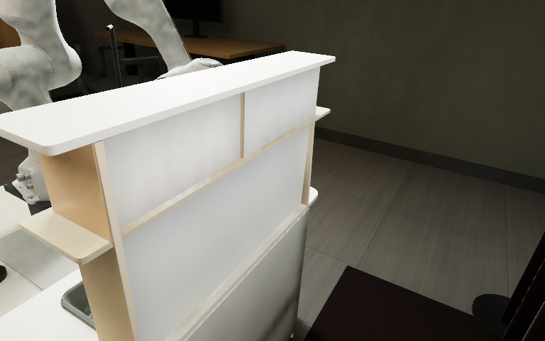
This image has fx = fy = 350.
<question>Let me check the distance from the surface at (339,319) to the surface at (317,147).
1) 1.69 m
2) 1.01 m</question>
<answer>1)</answer>
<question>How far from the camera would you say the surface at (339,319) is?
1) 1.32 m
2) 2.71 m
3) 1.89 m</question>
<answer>1)</answer>
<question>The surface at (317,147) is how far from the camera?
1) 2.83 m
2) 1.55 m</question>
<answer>1)</answer>
